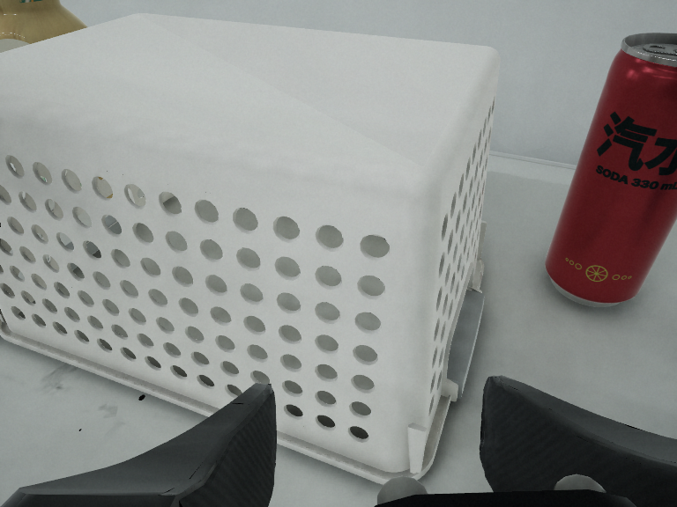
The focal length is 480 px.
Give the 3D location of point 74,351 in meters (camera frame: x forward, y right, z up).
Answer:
(0.262, -0.144, -0.054)

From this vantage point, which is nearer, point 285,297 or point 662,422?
point 662,422

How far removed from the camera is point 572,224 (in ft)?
0.916

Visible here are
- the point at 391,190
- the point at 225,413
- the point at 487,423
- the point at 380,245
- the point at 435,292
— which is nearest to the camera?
the point at 225,413

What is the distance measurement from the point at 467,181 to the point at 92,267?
6.46 inches

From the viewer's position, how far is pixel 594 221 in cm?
26.5

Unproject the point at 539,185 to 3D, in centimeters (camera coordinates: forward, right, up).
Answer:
(42.1, 17.6, 6.0)

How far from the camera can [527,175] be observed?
0.435m

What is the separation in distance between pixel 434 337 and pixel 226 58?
6.26 inches

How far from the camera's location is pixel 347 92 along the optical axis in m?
0.189

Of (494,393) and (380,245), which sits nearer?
(494,393)

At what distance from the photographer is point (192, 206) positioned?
168 mm

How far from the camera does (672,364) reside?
0.867ft

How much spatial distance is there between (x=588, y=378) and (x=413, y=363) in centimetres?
13.7

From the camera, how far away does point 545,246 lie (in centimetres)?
35.0

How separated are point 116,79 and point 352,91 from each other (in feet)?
0.327

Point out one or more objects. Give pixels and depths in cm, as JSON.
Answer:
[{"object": "white basket", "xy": [270, 136], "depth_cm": 15.6}]

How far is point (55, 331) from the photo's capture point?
0.257 metres
